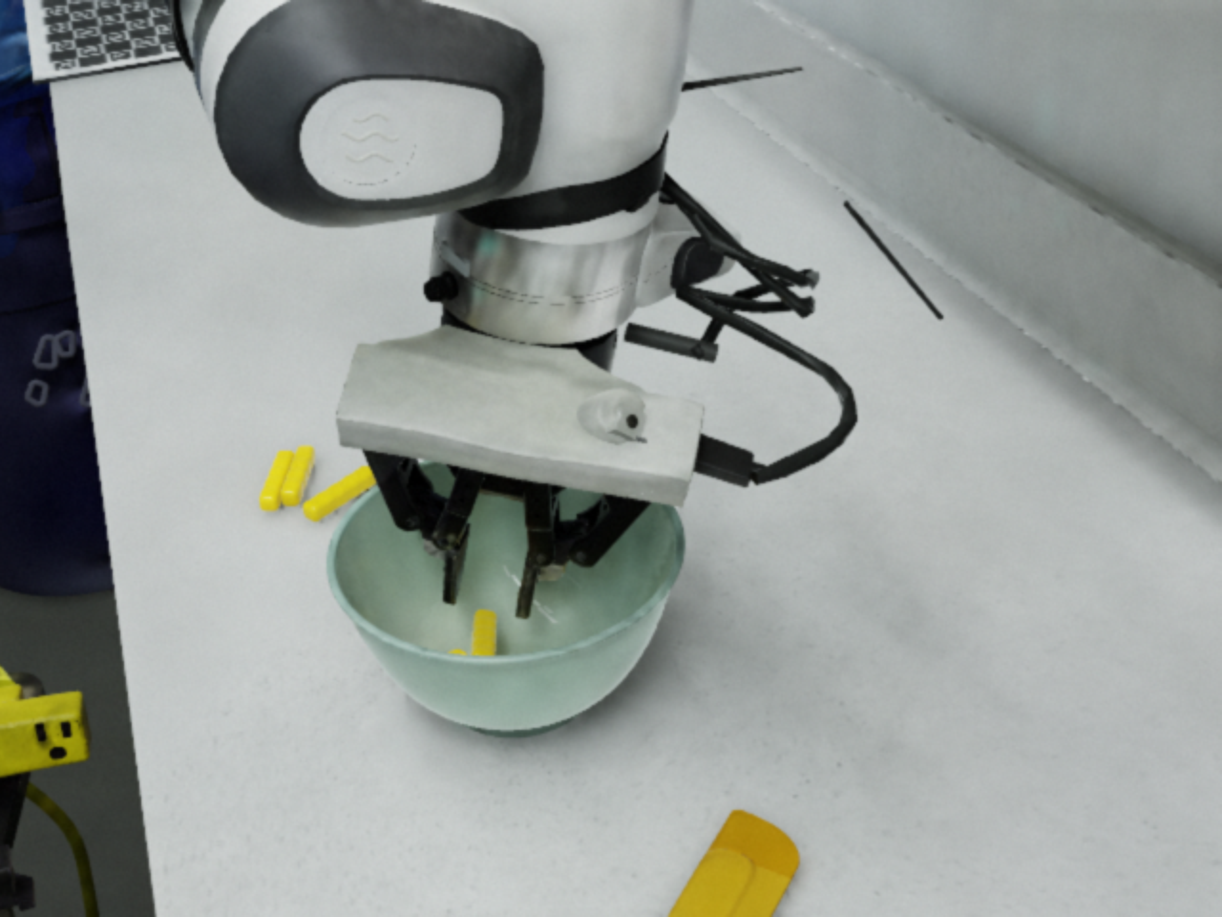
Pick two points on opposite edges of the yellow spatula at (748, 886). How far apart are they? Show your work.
Actual span ≈ 3.7 cm
Opposite edges: (702, 859), (778, 904)
Apparent span = √((778 - 702)² + (904 - 859)²) = 88 px
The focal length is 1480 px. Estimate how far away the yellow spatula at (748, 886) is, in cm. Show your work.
Distance = focal length × actual span / apparent span = 1480 × 3.7 / 88 = 62.2 cm
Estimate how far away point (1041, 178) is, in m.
0.946
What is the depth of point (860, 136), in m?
1.166
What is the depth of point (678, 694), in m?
0.720
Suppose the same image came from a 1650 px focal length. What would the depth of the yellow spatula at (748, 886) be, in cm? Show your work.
Distance = focal length × actual span / apparent span = 1650 × 3.7 / 88 = 69.4 cm
